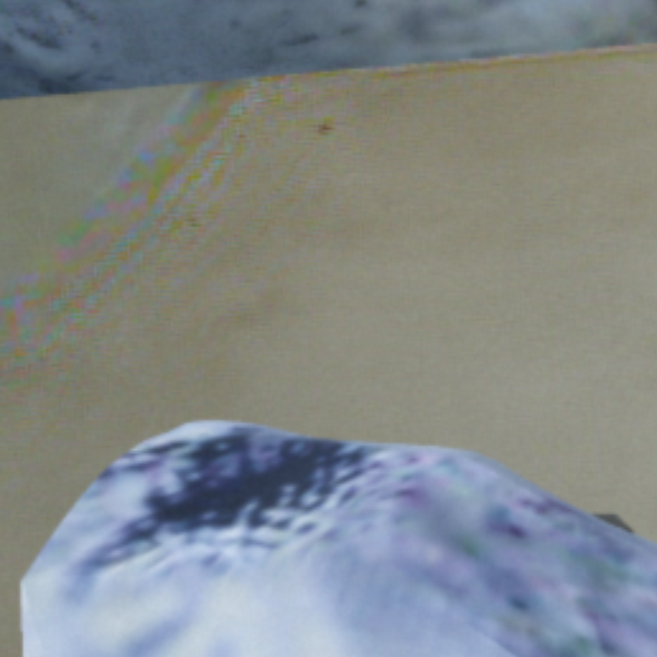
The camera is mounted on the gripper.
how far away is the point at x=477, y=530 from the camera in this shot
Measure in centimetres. around 4.9 centimetres
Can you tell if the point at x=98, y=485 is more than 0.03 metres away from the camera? yes
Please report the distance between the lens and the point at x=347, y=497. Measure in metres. around 0.051 metres
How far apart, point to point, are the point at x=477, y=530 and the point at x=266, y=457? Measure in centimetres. around 1.5 centimetres
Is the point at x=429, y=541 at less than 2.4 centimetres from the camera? no
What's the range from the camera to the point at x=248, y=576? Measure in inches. around 1.8 inches
